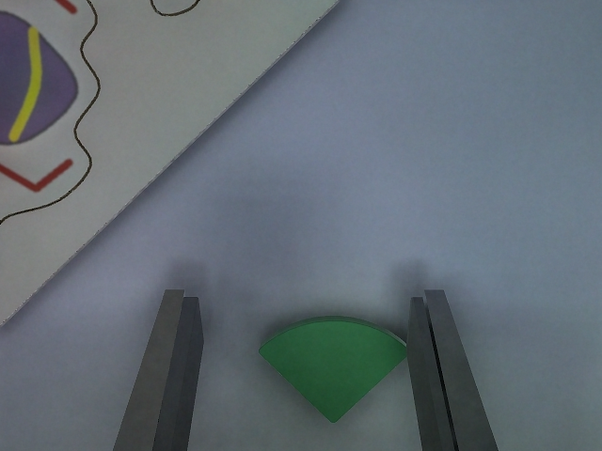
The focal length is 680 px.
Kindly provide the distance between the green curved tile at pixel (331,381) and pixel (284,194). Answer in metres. 0.045 meters
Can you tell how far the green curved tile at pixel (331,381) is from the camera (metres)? 0.158 meters
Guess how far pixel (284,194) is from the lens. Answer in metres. 0.157 meters
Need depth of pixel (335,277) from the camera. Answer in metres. 0.160 meters
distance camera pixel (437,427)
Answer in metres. 0.115 meters
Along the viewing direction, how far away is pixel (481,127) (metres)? 0.155 meters
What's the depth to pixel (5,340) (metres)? 0.162 meters
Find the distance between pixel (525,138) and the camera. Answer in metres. 0.155 meters
